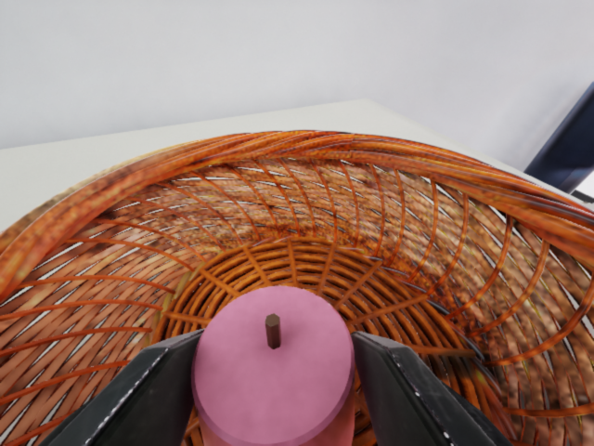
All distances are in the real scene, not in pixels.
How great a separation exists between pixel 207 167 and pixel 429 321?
176mm

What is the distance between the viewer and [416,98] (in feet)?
1.766

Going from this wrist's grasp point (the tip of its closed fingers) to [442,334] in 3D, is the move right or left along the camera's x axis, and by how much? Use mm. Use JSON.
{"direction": "right", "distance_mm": 91}

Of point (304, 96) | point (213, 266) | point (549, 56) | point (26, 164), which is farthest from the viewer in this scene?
point (549, 56)

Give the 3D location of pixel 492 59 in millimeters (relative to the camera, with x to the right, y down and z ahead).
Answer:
(469, -391, 536)

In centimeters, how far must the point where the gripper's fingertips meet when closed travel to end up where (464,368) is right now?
10.2

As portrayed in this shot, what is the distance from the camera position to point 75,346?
0.105m

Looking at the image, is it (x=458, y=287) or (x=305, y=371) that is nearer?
(x=305, y=371)

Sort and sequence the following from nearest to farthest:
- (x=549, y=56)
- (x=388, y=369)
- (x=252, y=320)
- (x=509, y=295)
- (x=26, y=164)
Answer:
1. (x=388, y=369)
2. (x=252, y=320)
3. (x=509, y=295)
4. (x=26, y=164)
5. (x=549, y=56)

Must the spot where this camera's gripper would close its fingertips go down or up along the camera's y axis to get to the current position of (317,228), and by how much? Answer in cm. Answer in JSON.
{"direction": "up", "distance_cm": 4.1}

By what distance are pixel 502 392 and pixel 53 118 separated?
0.592m

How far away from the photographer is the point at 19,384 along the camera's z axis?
3.40 inches

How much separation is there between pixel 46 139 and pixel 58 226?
414 mm

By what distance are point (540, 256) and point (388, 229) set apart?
7.5 centimetres

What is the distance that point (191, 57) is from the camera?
356 millimetres

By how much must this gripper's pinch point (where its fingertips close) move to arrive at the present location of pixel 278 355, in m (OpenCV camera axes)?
(0.001, -0.006, -0.020)

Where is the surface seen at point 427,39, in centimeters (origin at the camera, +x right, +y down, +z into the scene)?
(26.6, -37.4, 45.7)

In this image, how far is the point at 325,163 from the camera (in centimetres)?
15.8

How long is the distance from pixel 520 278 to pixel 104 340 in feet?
0.698

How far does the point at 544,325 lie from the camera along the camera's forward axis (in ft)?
0.335

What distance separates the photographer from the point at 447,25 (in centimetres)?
45.2

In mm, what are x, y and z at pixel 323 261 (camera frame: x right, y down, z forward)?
(20, 28, 165)

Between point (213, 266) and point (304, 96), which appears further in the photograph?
point (304, 96)

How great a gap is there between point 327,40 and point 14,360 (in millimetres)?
520

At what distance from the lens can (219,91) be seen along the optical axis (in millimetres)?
399

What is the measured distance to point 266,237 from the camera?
18.6cm

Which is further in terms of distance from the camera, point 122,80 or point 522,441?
point 122,80
